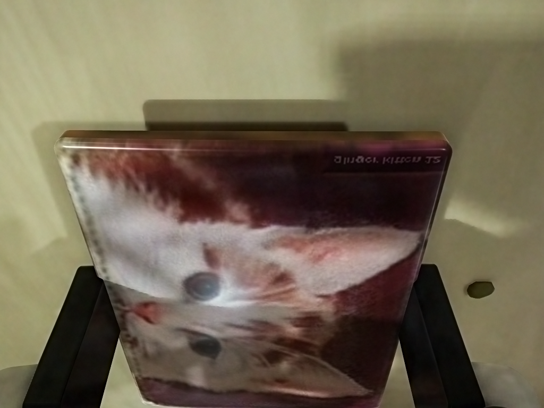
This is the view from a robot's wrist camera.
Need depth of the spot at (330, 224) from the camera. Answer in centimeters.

10.1 centimeters

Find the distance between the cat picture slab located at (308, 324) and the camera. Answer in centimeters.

12.3 centimeters

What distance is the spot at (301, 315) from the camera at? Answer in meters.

0.121 meters

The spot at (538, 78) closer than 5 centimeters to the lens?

no

